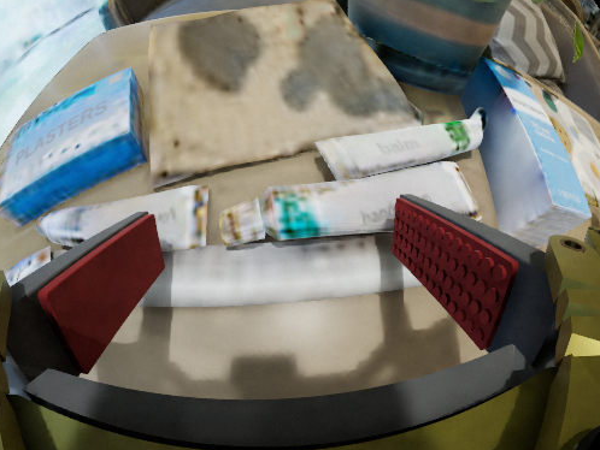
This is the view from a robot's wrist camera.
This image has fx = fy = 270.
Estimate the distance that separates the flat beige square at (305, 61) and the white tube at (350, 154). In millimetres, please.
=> about 67 millimetres
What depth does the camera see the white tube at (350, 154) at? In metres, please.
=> about 0.119 metres
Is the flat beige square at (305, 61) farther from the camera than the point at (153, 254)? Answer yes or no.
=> yes
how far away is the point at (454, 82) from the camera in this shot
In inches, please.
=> about 5.9 inches
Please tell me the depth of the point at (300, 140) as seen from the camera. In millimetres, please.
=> about 132 millimetres
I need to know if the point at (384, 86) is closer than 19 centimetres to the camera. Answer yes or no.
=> yes
